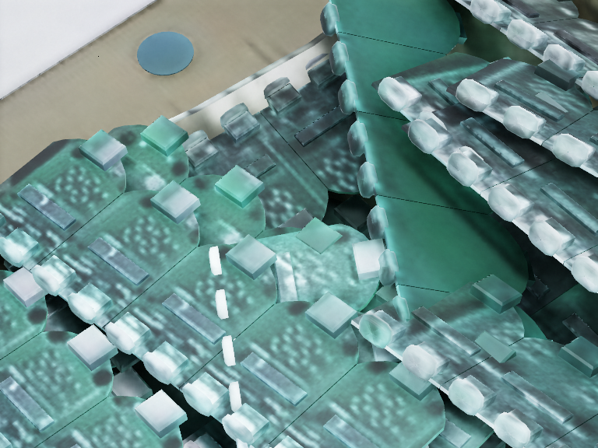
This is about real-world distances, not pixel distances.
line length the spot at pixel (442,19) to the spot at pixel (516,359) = 118 millimetres
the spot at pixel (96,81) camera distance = 678 millimetres
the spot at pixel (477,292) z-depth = 532 millimetres
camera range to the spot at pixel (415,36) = 589 millimetres
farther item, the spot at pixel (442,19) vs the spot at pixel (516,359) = the spot at pixel (442,19)
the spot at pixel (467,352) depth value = 513 millimetres
